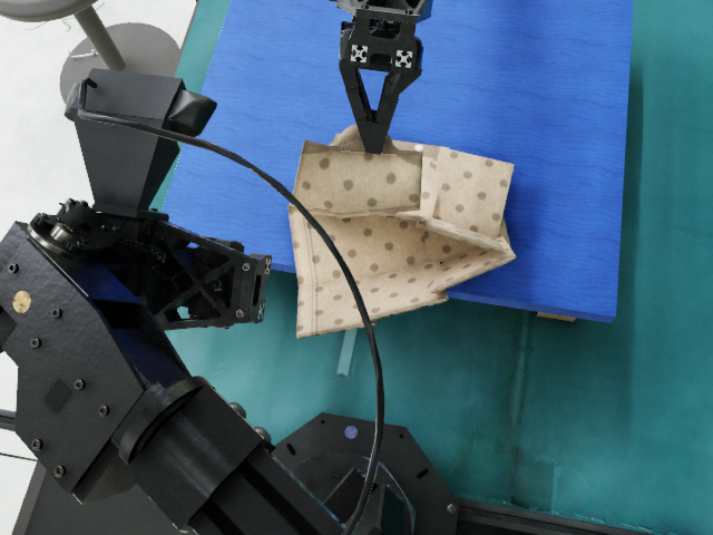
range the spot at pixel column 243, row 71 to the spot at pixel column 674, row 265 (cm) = 53.2
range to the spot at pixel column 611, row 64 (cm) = 72.8
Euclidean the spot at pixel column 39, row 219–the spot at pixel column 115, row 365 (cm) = 8.6
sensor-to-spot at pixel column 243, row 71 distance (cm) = 75.8
